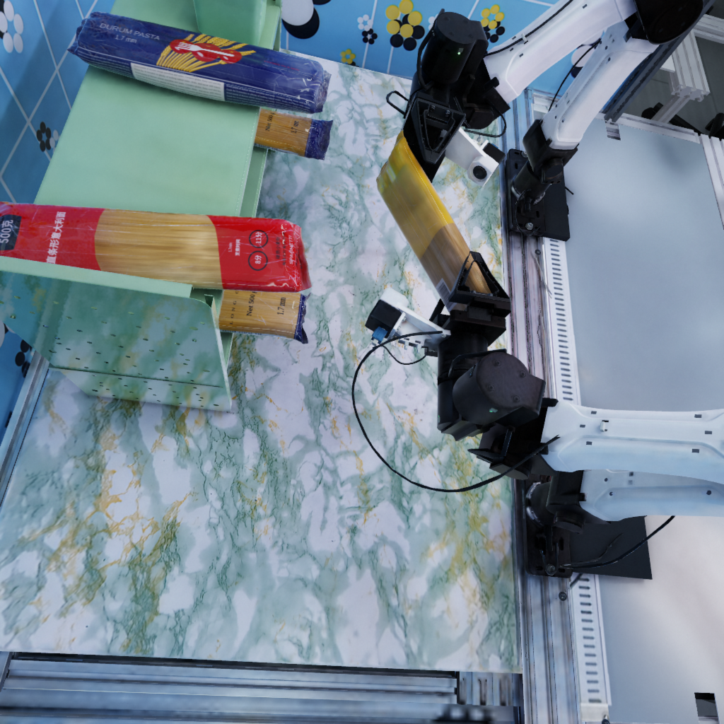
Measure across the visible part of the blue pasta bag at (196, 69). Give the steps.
Physical size ≈ 7.2 cm
Endpoints: (191, 94), (205, 34)
Apparent size = sqrt((205 - 191)^2 + (94 - 34)^2) = 62 px
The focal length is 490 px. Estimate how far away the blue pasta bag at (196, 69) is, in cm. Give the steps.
Depth = focal length * physical size / apparent size = 490 * 7.2 / 62 = 56.9 cm
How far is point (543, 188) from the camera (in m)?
0.925
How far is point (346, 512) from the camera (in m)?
0.702
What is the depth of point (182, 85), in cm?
54.6
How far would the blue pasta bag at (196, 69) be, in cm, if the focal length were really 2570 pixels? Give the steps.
Depth = focal length * physical size / apparent size = 2570 * 7.2 / 62 = 298.5 cm
